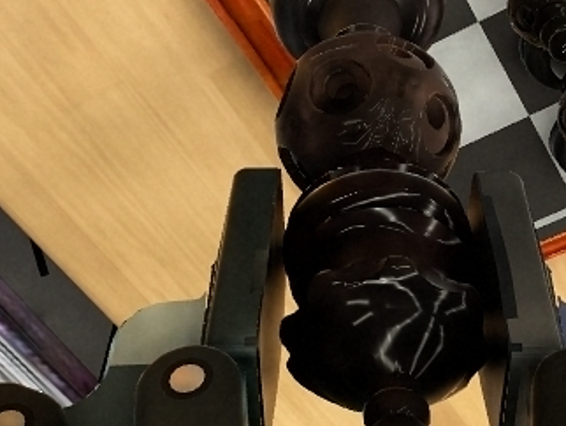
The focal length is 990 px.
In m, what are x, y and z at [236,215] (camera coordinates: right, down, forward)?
(-0.006, 0.000, 0.136)

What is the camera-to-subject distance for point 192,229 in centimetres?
37.5

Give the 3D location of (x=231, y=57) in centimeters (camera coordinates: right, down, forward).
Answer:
(-1.7, -5.2, 32.7)

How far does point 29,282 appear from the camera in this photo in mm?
1757

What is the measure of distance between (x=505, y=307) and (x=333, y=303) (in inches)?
0.84

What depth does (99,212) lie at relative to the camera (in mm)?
371

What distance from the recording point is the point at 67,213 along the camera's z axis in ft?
1.221

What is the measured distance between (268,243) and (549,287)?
0.121ft

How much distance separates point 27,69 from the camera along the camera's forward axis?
1.093 ft

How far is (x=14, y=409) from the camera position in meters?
0.108

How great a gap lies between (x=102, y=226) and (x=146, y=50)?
0.079 metres

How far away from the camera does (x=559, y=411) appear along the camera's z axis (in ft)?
0.343

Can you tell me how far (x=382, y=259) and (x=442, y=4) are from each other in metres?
0.091

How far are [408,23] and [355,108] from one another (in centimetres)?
5.2

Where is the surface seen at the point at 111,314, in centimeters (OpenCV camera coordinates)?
(-6.9, 4.0, 40.5)

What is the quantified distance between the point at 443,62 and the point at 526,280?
0.618ft

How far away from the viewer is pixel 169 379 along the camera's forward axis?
0.361 feet

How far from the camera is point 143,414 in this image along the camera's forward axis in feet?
0.350
